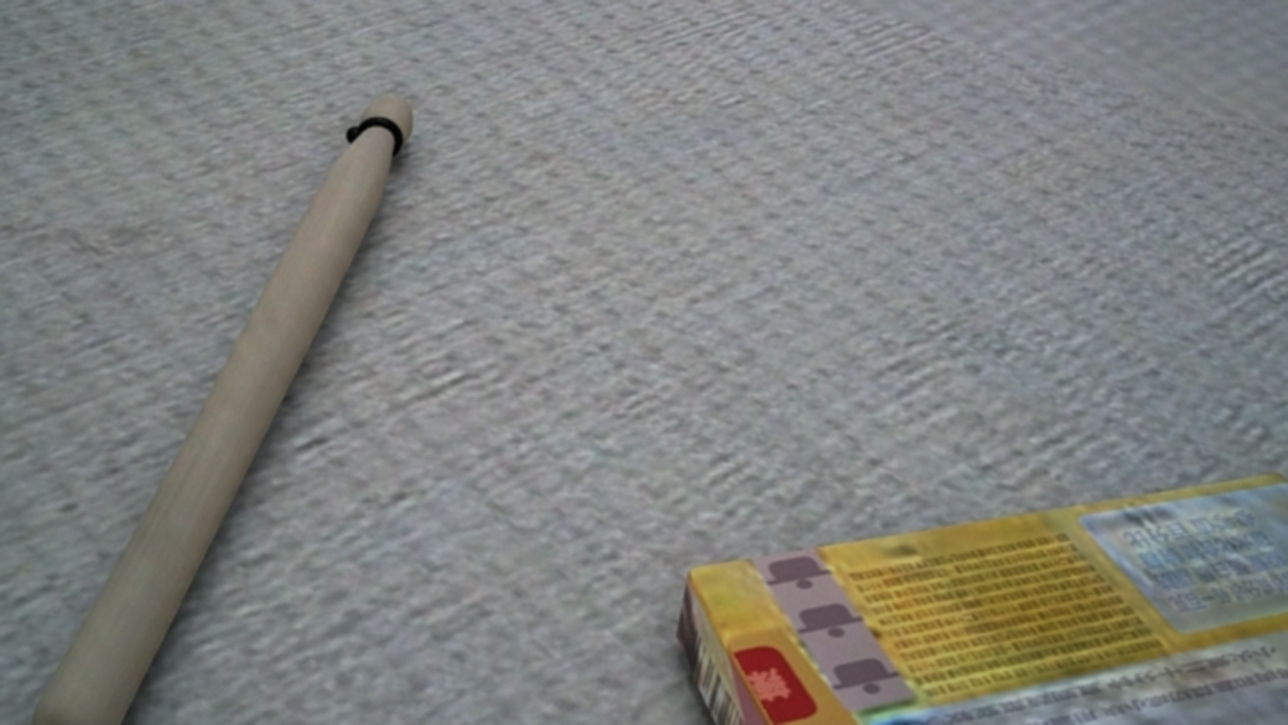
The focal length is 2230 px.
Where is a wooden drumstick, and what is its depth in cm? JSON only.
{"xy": [119, 640], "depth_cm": 41.4}
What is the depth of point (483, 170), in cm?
58.8
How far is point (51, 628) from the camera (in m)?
0.43
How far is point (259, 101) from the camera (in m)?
0.60
